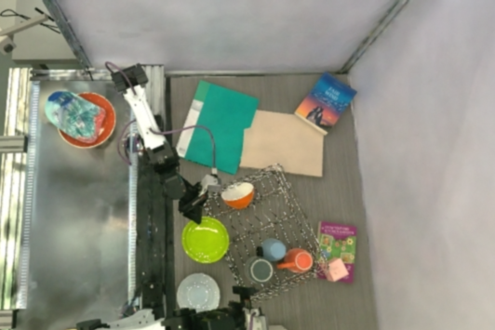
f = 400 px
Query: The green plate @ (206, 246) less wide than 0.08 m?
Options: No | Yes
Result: No
